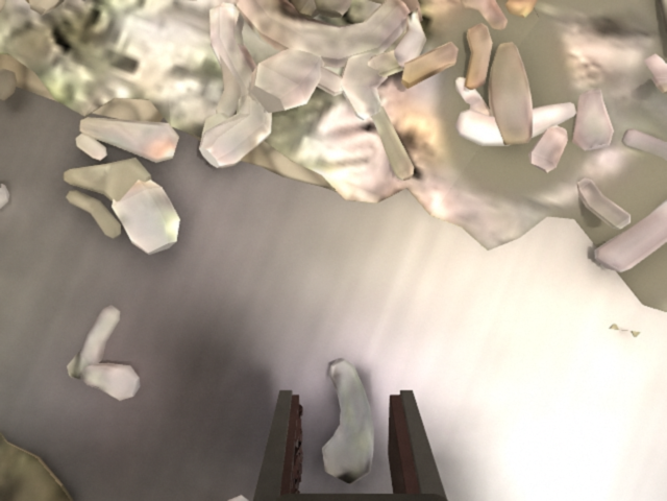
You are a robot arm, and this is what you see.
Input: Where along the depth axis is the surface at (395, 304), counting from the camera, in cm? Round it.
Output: 22 centimetres.
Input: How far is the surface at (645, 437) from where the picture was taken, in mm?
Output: 217 millimetres.
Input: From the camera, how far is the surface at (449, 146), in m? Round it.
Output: 0.22 metres.
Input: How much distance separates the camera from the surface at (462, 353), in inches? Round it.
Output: 9 inches.
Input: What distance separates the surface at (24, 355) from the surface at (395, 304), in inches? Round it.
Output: 5 inches.
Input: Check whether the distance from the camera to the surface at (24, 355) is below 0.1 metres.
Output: Nope.
